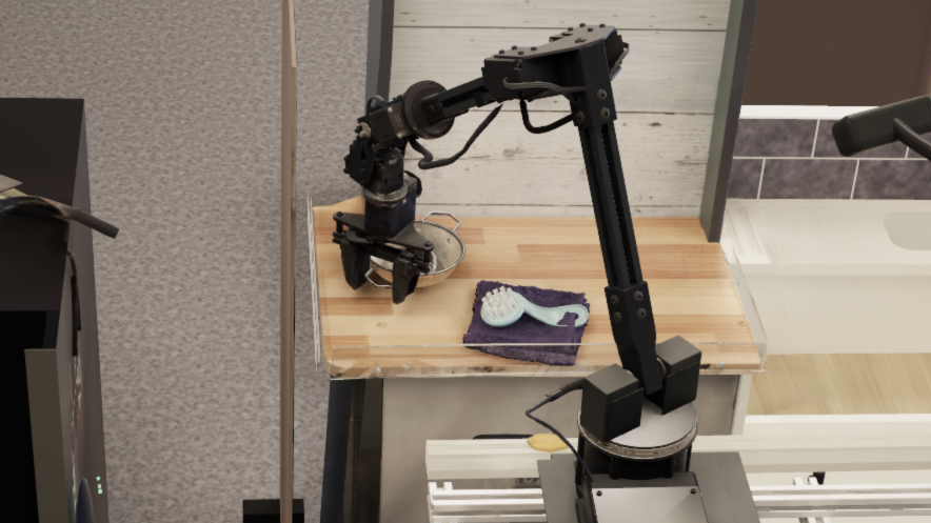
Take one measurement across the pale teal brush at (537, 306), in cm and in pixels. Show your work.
Actual size ≈ 9.8 cm
Edges: (482, 306), (585, 307)
Size in pixels = √((585 - 482)² + (307 - 306)²) = 103 px
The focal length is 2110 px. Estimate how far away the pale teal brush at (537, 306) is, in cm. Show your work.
Depth = focal length × actual size / size in pixels = 2110 × 9.8 / 103 = 200.8 cm
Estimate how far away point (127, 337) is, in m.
2.898
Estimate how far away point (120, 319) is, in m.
2.931
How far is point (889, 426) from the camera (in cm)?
206.2
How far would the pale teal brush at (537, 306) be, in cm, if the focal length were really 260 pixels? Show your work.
Depth = focal length × actual size / size in pixels = 260 × 9.8 / 103 = 24.7 cm
